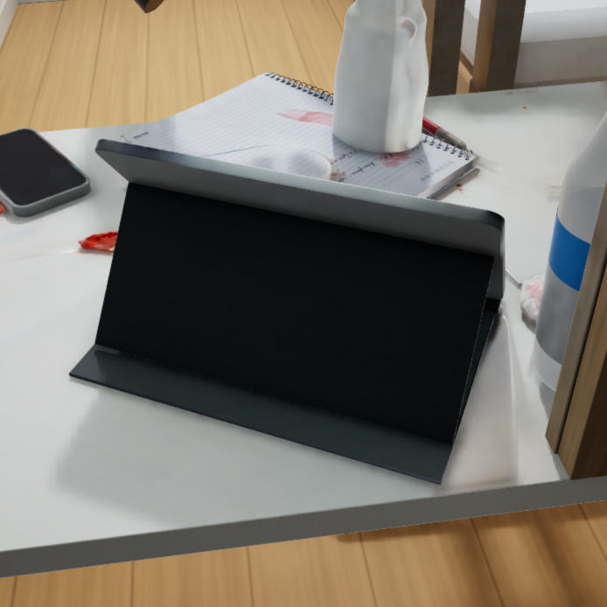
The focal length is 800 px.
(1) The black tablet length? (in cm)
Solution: 25.9 cm
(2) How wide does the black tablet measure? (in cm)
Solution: 16.4 cm
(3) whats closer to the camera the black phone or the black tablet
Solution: the black tablet
